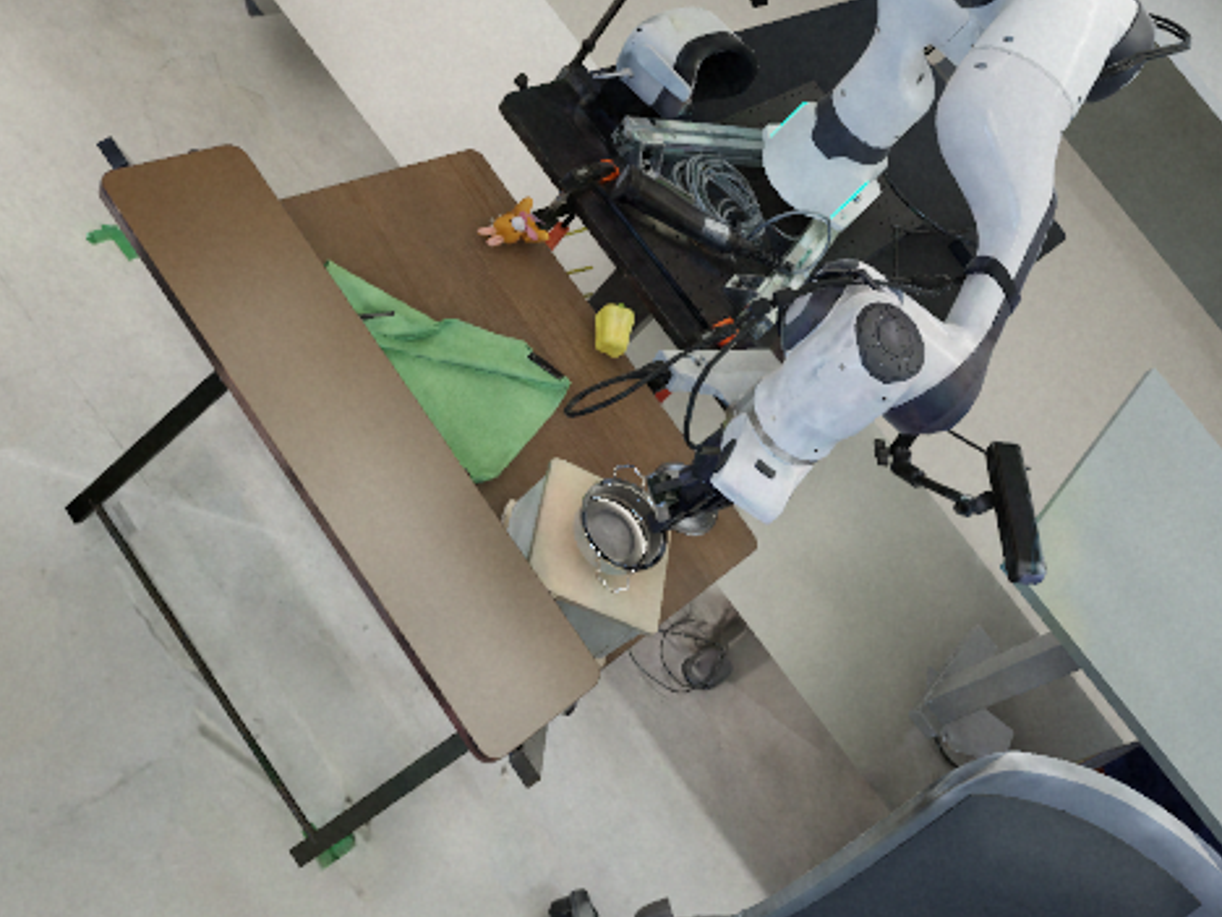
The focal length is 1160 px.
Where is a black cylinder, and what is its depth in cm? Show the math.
Location: (729, 239)
Edge pixels: (619, 178), (796, 266)
Span in pixels = √((796 - 619)² + (266 - 178)²) = 198 px
Physical span ≈ 26.7 cm
Depth = focal length × physical span / span in pixels = 1160 × 26.7 / 198 = 156.4 cm
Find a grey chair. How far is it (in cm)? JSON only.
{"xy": [1077, 871], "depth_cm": 119.0}
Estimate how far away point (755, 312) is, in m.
0.955
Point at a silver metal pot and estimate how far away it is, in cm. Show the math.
Location: (622, 523)
Edge pixels: (590, 487), (650, 567)
Span in pixels = √((650 - 590)² + (567 - 487)²) = 100 px
Physical span ≈ 10.0 cm
Depth = focal length × physical span / span in pixels = 1160 × 10.0 / 100 = 116.0 cm
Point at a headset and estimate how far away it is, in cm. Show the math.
Location: (659, 48)
Edge pixels: (600, 90), (739, 39)
Span in pixels = √((739 - 600)² + (90 - 39)²) = 148 px
Physical span ≈ 20.5 cm
Depth = focal length × physical span / span in pixels = 1160 × 20.5 / 148 = 160.7 cm
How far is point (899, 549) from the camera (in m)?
2.689
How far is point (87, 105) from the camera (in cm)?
207.5
